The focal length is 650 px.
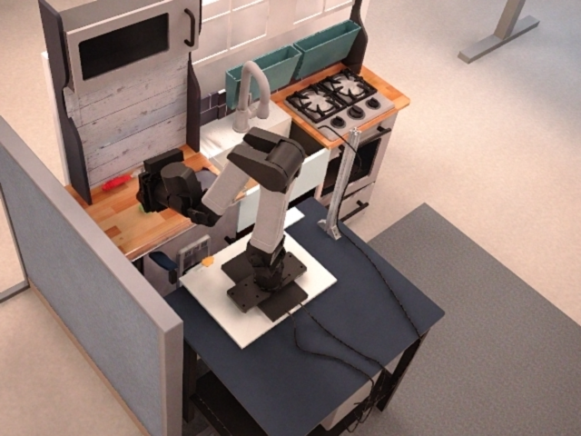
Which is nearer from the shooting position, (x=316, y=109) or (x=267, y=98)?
(x=267, y=98)

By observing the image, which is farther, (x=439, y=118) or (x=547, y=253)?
(x=439, y=118)

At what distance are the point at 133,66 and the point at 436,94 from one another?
190.8 centimetres

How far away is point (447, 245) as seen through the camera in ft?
7.905

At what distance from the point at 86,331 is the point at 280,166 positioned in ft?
2.796

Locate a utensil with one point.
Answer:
[106, 185]

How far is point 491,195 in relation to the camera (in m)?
2.621

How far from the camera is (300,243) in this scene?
64.69 inches

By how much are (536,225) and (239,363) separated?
1596 millimetres

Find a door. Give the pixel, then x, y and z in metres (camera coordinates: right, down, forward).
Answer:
[162, 36], at (-0.285, -0.404, 1.447)

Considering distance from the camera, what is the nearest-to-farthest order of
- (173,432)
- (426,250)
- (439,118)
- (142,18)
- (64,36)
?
1. (64,36)
2. (142,18)
3. (173,432)
4. (426,250)
5. (439,118)

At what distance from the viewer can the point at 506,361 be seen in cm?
211.2

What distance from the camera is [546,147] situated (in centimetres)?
287.3

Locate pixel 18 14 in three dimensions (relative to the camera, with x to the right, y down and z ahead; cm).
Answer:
(-126.3, -94.7, 301.1)

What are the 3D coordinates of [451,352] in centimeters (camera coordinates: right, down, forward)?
(52.3, 43.8, 210.5)

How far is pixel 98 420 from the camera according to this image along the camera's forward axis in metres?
1.810

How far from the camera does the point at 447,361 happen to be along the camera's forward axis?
208.2 centimetres

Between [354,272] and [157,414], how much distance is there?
1.936 ft

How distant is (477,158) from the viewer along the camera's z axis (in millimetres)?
2762

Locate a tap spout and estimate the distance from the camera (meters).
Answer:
(266, 93), 1.670 meters
